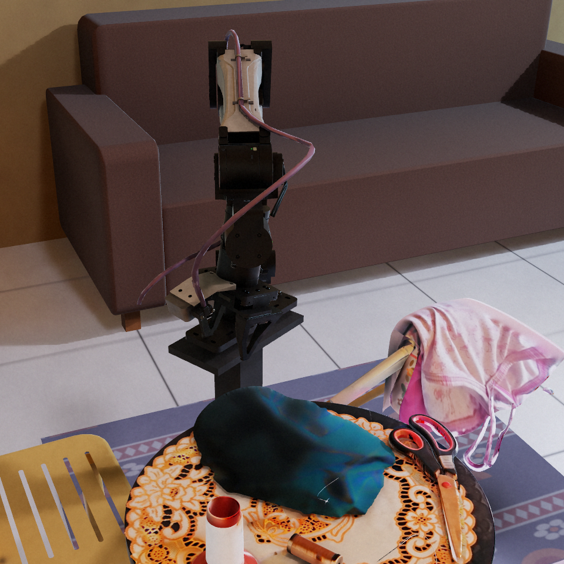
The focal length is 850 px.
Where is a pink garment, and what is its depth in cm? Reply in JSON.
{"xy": [489, 369], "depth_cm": 129.7}
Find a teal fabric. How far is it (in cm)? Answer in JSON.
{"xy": [275, 460], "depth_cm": 105.9}
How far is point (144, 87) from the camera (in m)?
2.919
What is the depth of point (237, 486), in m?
1.019
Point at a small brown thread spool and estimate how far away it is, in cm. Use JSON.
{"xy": [312, 549], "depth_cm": 90.6}
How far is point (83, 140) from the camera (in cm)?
250.4
